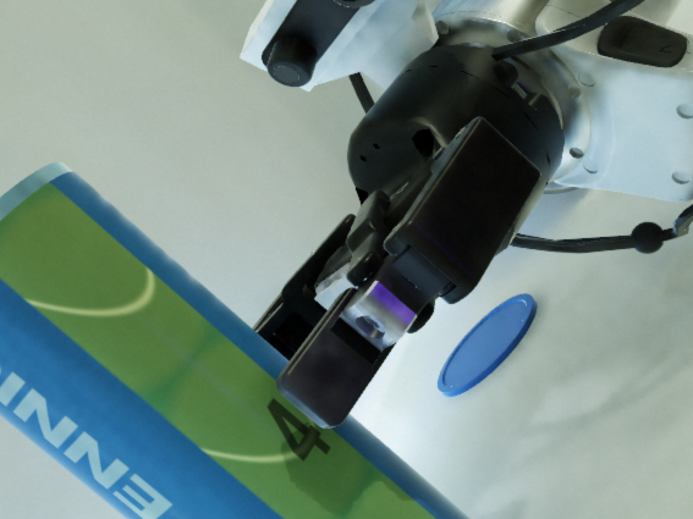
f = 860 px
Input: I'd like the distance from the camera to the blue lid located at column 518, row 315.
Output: About 48.2 cm
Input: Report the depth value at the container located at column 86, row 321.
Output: About 24.0 cm
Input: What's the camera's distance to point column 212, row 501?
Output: About 24.6 cm
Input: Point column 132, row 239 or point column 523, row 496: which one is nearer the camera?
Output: Point column 132, row 239
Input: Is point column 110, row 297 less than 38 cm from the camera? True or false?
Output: True
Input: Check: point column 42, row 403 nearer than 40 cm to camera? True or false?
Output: True
